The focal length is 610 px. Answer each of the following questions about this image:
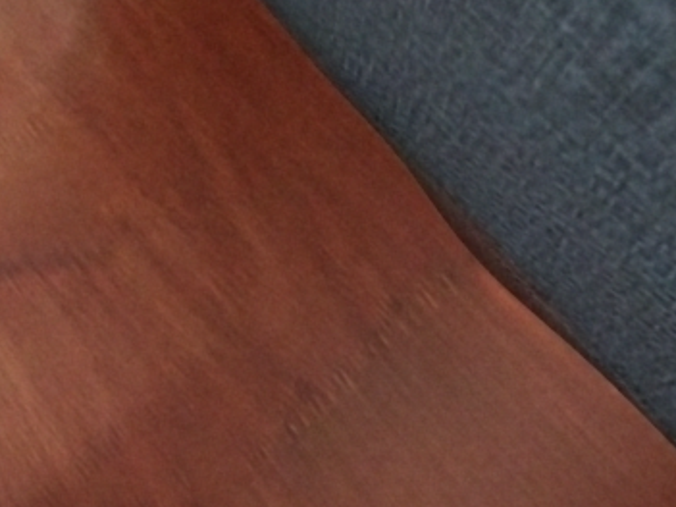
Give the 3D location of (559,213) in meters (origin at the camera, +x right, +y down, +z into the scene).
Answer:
(0.087, -0.015, 0.268)

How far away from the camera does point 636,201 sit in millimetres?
234

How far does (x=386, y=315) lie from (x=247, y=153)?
10.7 centimetres

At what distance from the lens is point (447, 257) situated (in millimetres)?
312

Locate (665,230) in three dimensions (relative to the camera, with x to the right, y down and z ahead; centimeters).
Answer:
(10.9, -0.7, 23.3)

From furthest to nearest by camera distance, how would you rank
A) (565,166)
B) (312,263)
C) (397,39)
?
(312,263) > (397,39) > (565,166)

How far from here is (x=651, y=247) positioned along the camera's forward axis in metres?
0.242

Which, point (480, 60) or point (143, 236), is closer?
point (480, 60)

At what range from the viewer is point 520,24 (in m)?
0.226

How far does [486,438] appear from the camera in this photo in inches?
11.21

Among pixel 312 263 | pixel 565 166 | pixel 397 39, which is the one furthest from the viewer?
pixel 312 263

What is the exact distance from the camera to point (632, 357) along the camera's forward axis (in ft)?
0.944

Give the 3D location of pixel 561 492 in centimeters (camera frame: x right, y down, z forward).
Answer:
(9.5, 10.5, 28.2)

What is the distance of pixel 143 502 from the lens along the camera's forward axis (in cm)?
25.0

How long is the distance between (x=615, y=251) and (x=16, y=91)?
0.291 metres

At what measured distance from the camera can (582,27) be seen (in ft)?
0.687

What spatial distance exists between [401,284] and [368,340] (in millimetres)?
32

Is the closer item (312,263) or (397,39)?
(397,39)

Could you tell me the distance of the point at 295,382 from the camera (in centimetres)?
27.9

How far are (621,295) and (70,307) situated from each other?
23.8cm

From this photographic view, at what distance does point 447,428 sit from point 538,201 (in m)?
0.105

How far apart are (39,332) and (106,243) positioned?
0.053m
